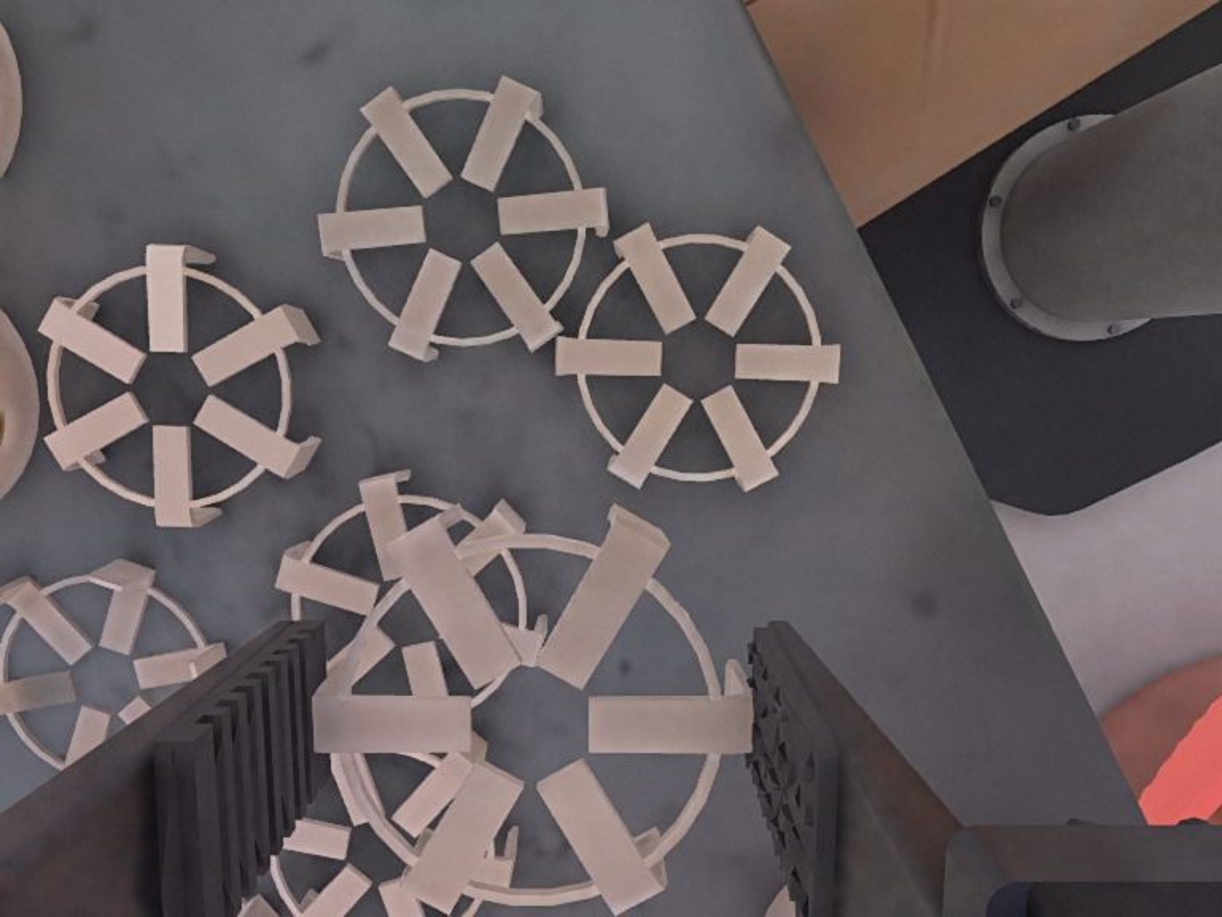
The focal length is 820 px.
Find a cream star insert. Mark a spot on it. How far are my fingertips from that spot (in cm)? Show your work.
Where the fingertips would meet: pixel (533, 698), depth: about 12.2 cm
Cream star insert: pixel (637, 540), depth: about 11.2 cm
Forward = object depth - fingertip depth = 11.2 - 12.2 = -1.0 cm
Right of the fingertips: about 1.5 cm
Down from the fingertips: about -2.4 cm
Total distance = sqrt(forward^2 + right^2 + down^2) = sqrt((-1.0)^2 + 1.5^2 + (-2.4)^2) = 3.0 cm
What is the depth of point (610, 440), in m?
0.184
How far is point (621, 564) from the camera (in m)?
0.112
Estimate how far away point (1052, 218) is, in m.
0.698
